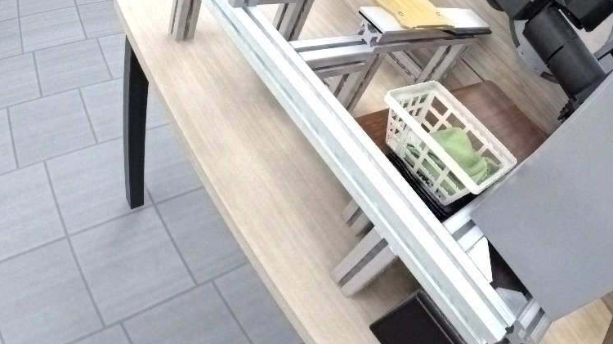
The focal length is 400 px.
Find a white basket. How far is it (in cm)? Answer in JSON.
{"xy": [431, 87], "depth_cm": 48.4}
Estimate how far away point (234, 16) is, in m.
0.467
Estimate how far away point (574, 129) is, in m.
0.294
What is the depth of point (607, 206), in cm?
28.7
